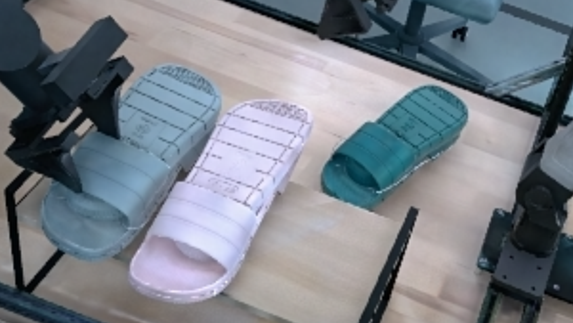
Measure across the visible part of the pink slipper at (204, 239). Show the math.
Actual size ≈ 10.1 cm
Edges: (156, 216), (243, 259)
Apparent size = √((243 − 156)² + (259 − 216)²) = 97 px
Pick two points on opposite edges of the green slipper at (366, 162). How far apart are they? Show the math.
Actual size ≈ 10.6 cm
Edges: (345, 137), (393, 192)
Apparent size = √((393 − 345)² + (192 − 137)²) = 73 px
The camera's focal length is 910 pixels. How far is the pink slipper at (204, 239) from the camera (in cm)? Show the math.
Depth = focal length × actual size / apparent size = 910 × 10.1 / 97 = 94.8 cm
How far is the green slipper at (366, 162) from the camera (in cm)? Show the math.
Depth = focal length × actual size / apparent size = 910 × 10.6 / 73 = 132.1 cm
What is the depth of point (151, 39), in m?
1.469
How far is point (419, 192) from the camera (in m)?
1.351
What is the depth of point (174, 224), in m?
0.937
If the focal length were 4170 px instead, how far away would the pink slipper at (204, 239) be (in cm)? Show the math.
Depth = focal length × actual size / apparent size = 4170 × 10.1 / 97 = 434.2 cm
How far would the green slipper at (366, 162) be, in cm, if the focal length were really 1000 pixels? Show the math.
Depth = focal length × actual size / apparent size = 1000 × 10.6 / 73 = 145.2 cm
